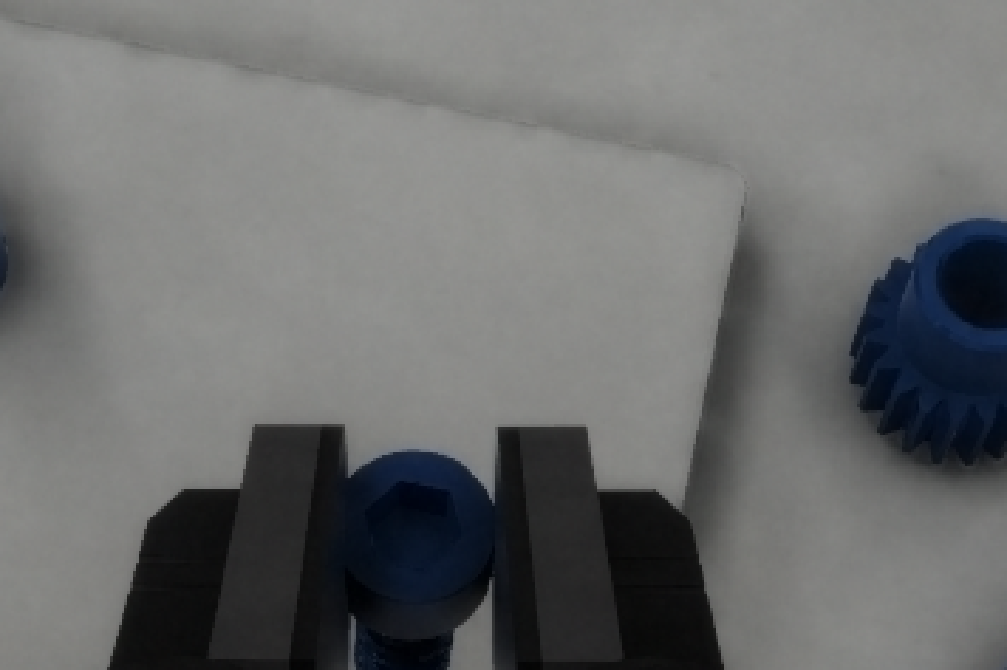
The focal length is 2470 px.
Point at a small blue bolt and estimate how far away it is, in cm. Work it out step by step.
Pixel: (448, 544)
Opposite edges: (345, 575), (492, 575)
Size in pixels = 492 - 345 = 147 px
Real size ~ 1.1 cm
Depth = focal length * real size / size in pixels = 2470 * 1.1 / 147 = 18.5 cm
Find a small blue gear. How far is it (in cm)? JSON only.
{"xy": [974, 343], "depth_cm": 24.7}
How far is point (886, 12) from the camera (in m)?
0.289
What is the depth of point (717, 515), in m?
0.261
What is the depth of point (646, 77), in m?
0.285
